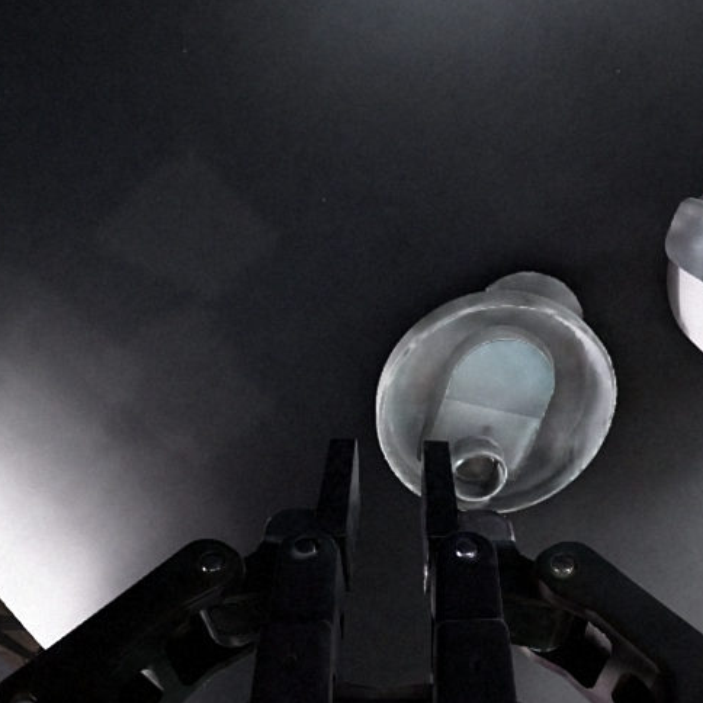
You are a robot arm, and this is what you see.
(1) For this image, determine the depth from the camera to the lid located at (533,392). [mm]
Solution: 189 mm
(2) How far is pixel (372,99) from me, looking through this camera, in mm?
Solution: 162 mm
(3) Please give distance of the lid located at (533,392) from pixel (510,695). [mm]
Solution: 135 mm
